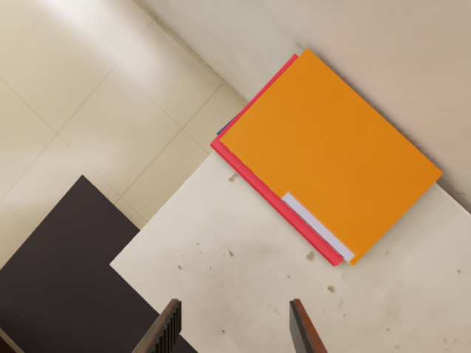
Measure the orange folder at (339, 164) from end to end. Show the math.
Physical size ≈ 35.0 cm
Opposite edges: (263, 92), (398, 220)
Size in the image = √((398 − 263)² + (220 − 92)²) = 186 px
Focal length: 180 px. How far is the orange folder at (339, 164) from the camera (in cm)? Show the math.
Distance from the camera = focal length × physical size / size in the image = 180 × 35.0 / 186 = 33.9 cm
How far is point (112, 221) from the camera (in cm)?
114.9
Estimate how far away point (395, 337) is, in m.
0.358
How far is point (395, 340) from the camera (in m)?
0.358
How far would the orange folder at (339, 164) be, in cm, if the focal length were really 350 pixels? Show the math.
Distance from the camera = focal length × physical size / size in the image = 350 × 35.0 / 186 = 65.9 cm
